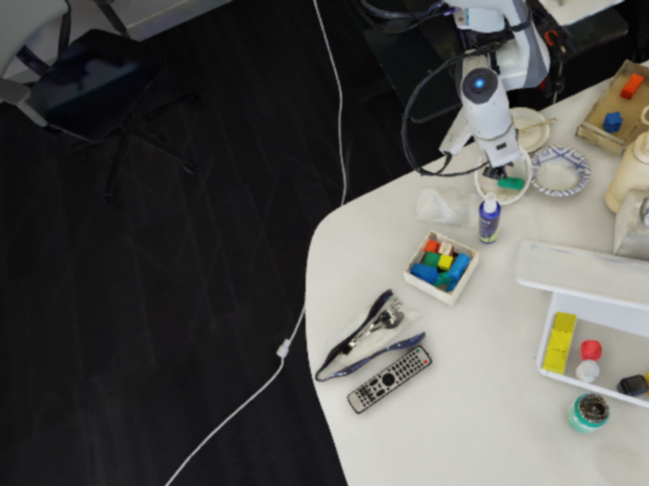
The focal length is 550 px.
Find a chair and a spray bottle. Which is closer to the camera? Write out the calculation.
Chair: at (82, 93), depth ≈ 219.6 cm
Spray bottle: at (491, 230), depth ≈ 128.1 cm
Compare the depths: 128.1 < 219.6
Closer: spray bottle
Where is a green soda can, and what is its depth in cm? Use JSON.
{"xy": [592, 407], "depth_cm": 103.8}
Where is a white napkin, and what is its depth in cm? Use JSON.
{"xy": [453, 205], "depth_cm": 139.2}
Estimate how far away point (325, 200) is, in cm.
237.8
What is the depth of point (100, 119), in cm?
212.2
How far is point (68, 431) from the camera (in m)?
2.109
